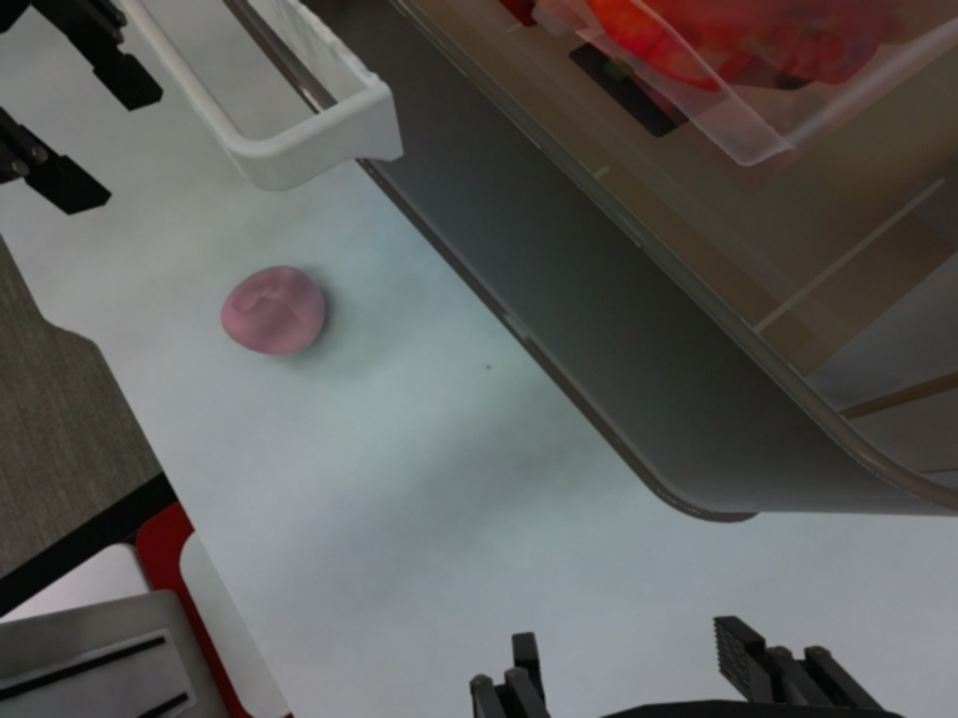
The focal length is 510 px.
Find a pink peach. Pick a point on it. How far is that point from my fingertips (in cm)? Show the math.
Where the fingertips would meet: pixel (627, 656), depth: about 17.1 cm
Pink peach: pixel (275, 294), depth: about 33.0 cm
Forward = object depth - fingertip depth = 33.0 - 17.1 = 15.9 cm
Right of the fingertips: about -18.1 cm
Down from the fingertips: about -14.1 cm
Total distance = sqrt(forward^2 + right^2 + down^2) = sqrt(15.9^2 + (-18.1)^2 + (-14.1)^2) = 27.9 cm
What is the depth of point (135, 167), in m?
0.431
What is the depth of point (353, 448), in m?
0.347
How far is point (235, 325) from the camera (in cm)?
32.6
